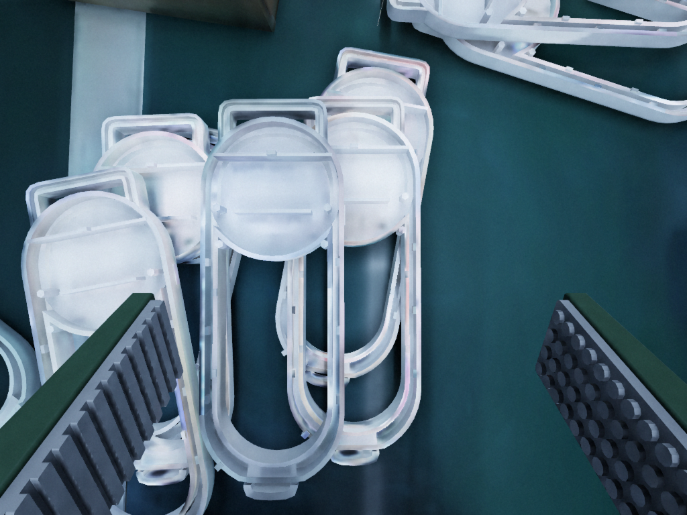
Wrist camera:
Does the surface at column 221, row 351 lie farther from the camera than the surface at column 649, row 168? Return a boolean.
False
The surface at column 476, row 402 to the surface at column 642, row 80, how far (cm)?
Roughly 19.9 cm.
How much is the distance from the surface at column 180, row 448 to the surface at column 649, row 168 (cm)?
Roughly 28.3 cm.
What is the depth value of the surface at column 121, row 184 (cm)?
Roughly 17.8 cm.
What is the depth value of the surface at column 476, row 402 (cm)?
Roughly 20.8 cm.
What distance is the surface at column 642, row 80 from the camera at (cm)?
Roughly 21.2 cm.
